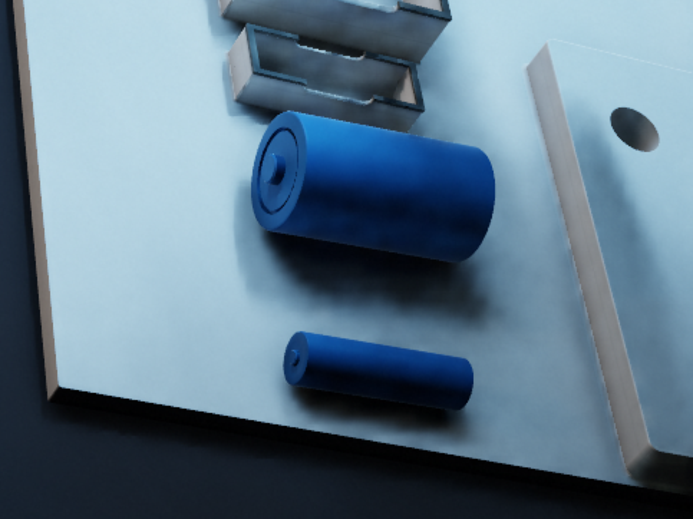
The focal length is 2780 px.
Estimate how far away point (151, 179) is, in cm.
74.4
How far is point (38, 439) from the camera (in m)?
0.678
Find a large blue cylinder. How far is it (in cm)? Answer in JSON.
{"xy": [444, 215], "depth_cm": 74.7}
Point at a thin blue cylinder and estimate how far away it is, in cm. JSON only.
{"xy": [326, 373], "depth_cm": 71.0}
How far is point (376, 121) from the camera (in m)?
0.792
